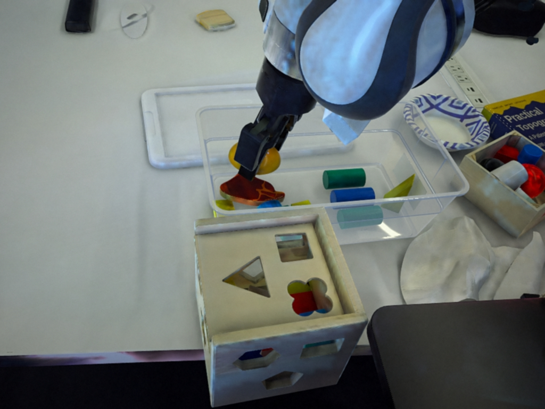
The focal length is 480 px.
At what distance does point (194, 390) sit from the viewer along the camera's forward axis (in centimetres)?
126.1

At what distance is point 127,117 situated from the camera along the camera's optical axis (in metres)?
0.811

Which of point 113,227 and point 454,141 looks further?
point 454,141

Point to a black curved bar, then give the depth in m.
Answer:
(77, 21), 0.961 m

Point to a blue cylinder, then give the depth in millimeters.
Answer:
(528, 156), 758 millimeters

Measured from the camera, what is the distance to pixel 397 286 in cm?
63.7

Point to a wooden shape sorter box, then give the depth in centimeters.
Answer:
(321, 264), 48.6 centimeters

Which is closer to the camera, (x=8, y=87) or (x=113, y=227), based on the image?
(x=113, y=227)

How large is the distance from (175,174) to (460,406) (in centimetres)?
50.2

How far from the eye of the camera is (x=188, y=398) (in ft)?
4.085

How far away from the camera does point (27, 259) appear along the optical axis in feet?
1.985

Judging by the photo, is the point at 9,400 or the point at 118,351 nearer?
the point at 118,351

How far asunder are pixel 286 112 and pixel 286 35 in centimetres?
9.4

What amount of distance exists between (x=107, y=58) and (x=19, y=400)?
87.3cm

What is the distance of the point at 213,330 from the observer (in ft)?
1.393

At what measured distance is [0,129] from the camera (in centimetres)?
75.9

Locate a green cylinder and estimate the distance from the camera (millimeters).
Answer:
[358,176], 729 millimeters

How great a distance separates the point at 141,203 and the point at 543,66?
0.942 metres

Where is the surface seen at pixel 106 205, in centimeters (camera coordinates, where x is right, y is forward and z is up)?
(-23.3, 67.8, -0.1)

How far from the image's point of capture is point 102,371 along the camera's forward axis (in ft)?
4.161

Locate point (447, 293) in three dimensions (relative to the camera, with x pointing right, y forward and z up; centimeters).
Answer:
(22.1, 60.8, -11.2)
